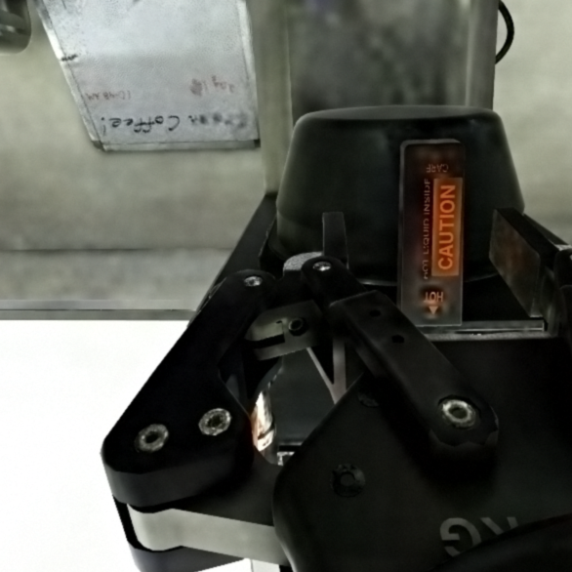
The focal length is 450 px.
how far away is the spot at pixel (154, 332) from the camera in this shot Answer: Approximately 475 millimetres
How much further from the camera does the spot at pixel (246, 562) appear to be than the spot at pixel (318, 449)? Answer: Approximately 527 millimetres
For this image, determine the depth of the spot at pixel (331, 379). Answer: Approximately 119 millimetres
Tell me the distance between the spot at pixel (331, 379) and the spot at pixel (318, 449). Answer: Approximately 41 millimetres
Could you figure out which of the spot at pixel (32, 151) and the spot at pixel (476, 51) is farther away? Answer: The spot at pixel (32, 151)
Estimate the distance between the camera and the spot at pixel (301, 360). Answer: Approximately 218 millimetres
